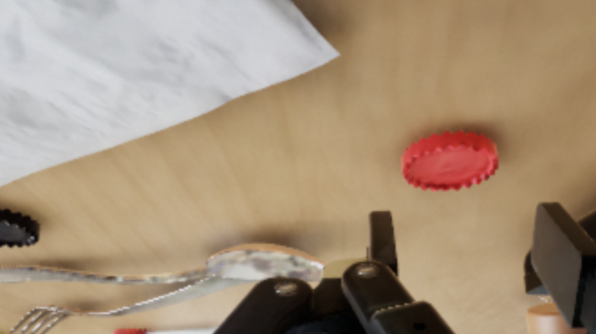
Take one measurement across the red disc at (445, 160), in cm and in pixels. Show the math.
Real span ≈ 3.2 cm
Edge pixels: (401, 160), (498, 160)
Span in pixels = 498 - 401 = 97 px
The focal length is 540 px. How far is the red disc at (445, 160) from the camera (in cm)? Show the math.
Depth = focal length * real span / span in pixels = 540 * 3.2 / 97 = 17.8 cm
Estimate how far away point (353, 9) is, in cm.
12.3
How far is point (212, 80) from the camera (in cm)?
13.6
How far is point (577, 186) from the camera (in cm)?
21.4
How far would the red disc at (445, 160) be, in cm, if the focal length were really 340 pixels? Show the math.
Depth = focal length * real span / span in pixels = 340 * 3.2 / 97 = 11.2 cm
